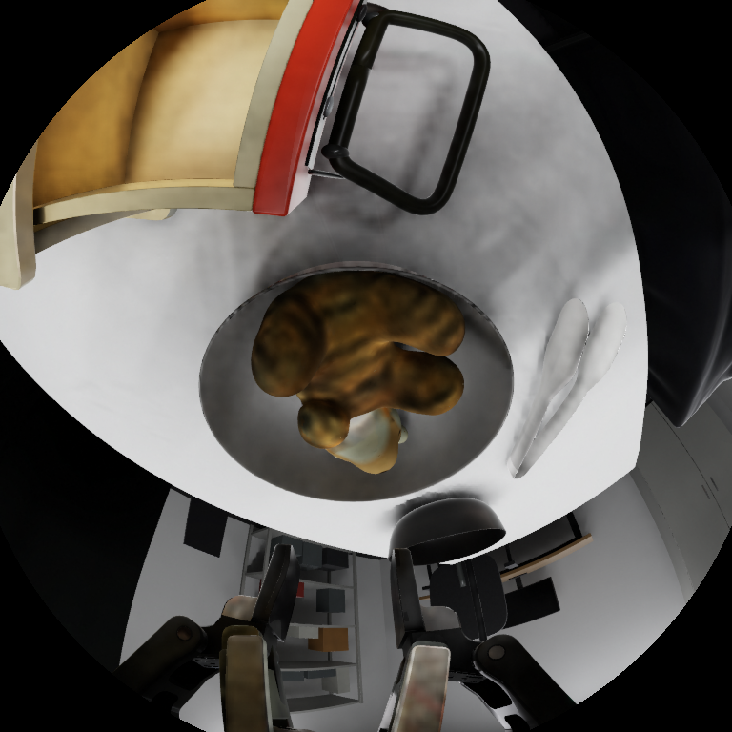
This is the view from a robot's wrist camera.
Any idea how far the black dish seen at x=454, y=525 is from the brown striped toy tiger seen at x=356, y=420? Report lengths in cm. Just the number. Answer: 21.1
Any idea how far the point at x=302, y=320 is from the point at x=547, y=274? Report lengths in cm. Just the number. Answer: 16.9
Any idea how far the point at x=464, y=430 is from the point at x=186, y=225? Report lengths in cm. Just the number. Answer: 22.6
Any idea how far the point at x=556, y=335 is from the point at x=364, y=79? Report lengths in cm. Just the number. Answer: 20.2
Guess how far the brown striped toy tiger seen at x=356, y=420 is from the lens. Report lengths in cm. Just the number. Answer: 17.5
